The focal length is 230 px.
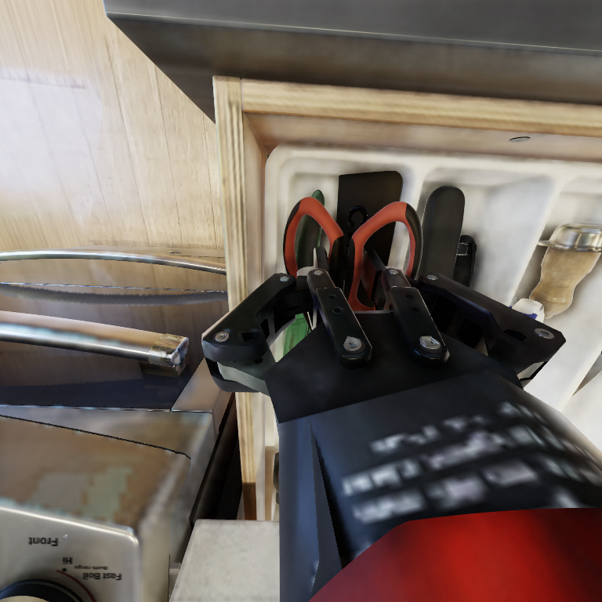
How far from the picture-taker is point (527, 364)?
85mm

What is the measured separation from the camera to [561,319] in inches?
8.56

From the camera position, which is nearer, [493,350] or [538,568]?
[538,568]

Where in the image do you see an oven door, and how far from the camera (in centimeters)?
(157, 269), 62.0 centimeters

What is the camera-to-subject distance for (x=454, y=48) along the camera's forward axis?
0.246ft

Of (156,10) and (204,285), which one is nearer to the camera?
(156,10)

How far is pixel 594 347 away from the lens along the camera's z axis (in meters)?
0.196

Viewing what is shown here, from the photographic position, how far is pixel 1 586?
109mm

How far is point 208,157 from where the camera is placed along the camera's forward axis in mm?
827

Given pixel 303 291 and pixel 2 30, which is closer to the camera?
pixel 303 291

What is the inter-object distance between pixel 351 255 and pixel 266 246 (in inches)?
2.36

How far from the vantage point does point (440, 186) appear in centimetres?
18.0

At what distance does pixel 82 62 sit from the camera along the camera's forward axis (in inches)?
28.56

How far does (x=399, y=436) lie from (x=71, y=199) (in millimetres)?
1291

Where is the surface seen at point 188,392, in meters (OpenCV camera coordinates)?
(-0.107, 0.087, 0.219)

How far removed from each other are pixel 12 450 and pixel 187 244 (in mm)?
928

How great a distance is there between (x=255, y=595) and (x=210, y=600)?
0.026m

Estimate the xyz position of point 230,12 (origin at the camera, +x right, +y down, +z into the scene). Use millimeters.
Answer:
(-22, -88, 70)

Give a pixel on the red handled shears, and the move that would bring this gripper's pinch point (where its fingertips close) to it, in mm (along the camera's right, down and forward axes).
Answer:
(353, 260), offset (4, 5, -20)
